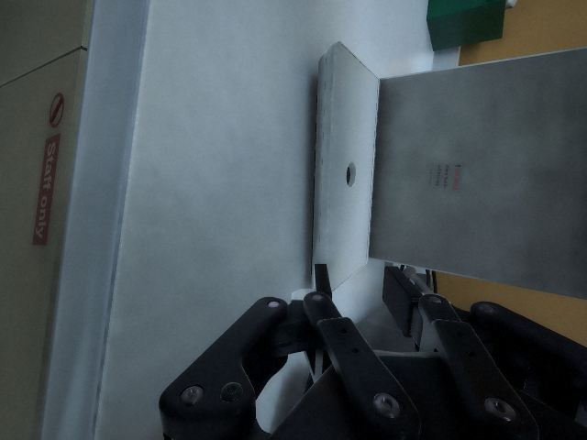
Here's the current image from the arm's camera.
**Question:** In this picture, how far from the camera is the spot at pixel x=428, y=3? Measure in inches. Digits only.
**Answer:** 19.8

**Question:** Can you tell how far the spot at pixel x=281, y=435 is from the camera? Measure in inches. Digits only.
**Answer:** 2.5

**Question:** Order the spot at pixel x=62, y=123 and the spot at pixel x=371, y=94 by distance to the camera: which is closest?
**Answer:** spot at pixel x=62, y=123

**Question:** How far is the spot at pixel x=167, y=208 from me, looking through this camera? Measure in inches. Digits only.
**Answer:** 4.6

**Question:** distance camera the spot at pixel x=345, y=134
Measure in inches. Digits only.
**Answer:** 8.1

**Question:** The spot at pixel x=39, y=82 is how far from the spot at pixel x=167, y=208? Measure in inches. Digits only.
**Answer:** 6.7

